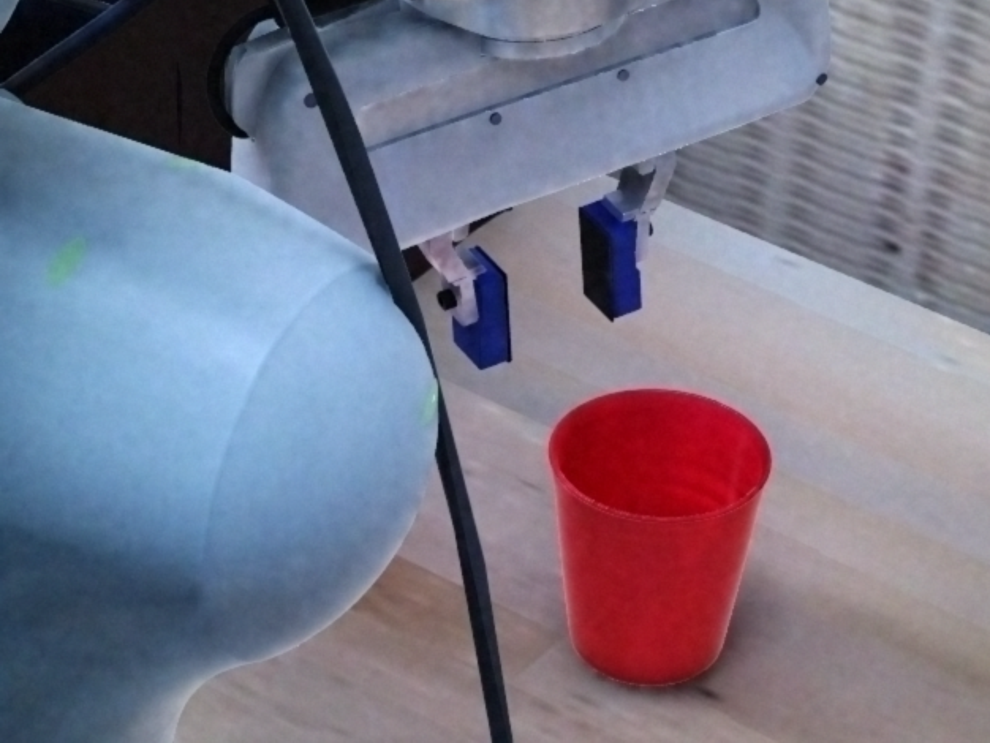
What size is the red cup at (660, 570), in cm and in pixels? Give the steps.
True size ≈ 10.4 cm
Endpoints: (660, 388), (660, 685)
Apparent size = 685 − 388 = 297 px
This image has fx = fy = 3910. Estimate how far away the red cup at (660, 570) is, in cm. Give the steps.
Distance = focal length × true size ÷ apparent size = 3910 × 10.4 ÷ 297 = 136.9 cm
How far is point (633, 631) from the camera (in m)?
1.343
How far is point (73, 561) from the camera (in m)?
0.846
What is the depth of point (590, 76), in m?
1.209
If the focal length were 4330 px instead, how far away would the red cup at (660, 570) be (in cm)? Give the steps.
Distance = focal length × true size ÷ apparent size = 4330 × 10.4 ÷ 297 = 151.6 cm
